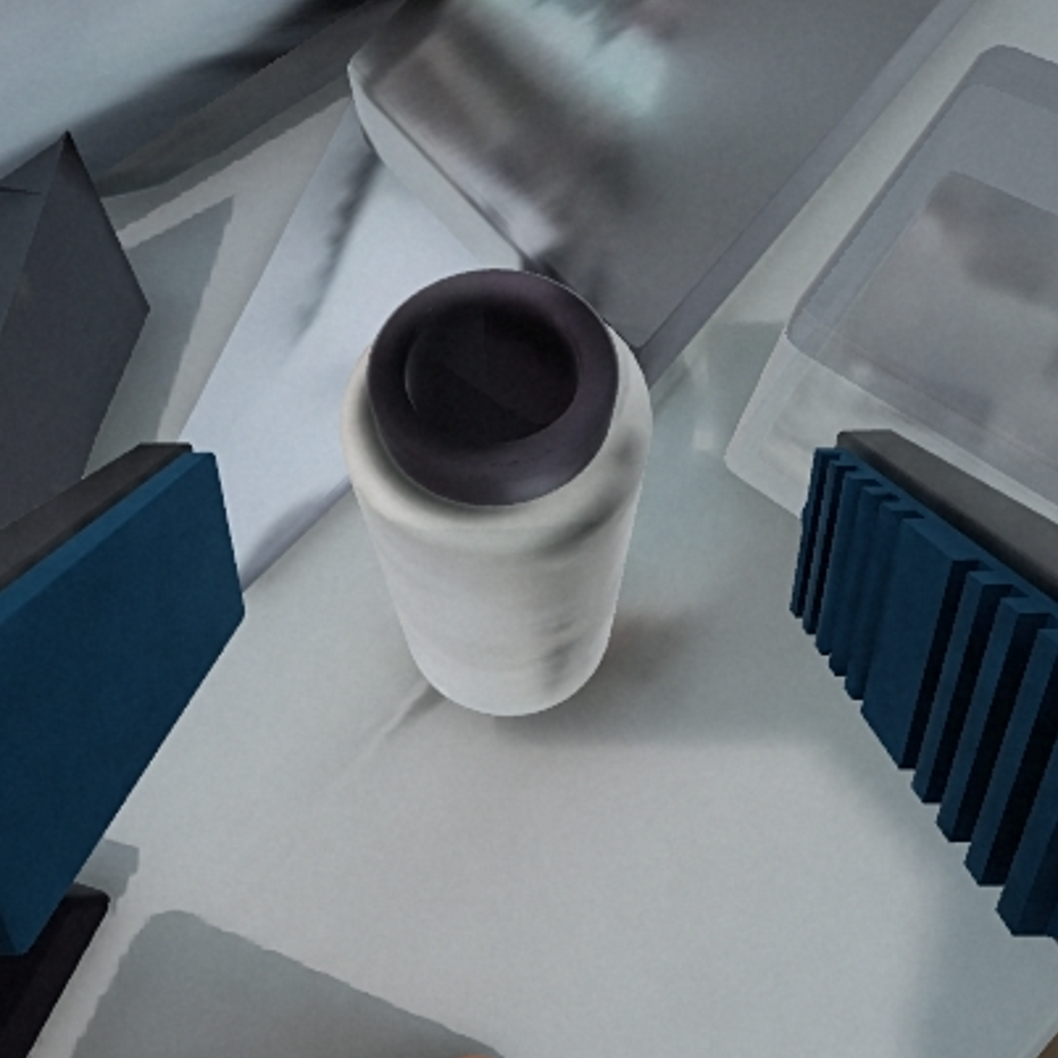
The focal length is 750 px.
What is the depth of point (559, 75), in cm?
22.8
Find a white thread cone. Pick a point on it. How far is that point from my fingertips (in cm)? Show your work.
Where the fingertips would meet: pixel (513, 531), depth ≈ 8.7 cm
White thread cone: pixel (490, 451), depth ≈ 8.8 cm
Ahead = object depth - fingertip depth = 8.8 - 8.7 = 0.1 cm
Right of the fingertips ≈ -0.3 cm
Down from the fingertips ≈ -1.0 cm
Total distance = √(ahead² + right² + down²) = √(0.1² + (-0.3)² + (-1.0)²) = 1.0 cm
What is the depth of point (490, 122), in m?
0.22
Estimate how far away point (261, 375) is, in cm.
22.2
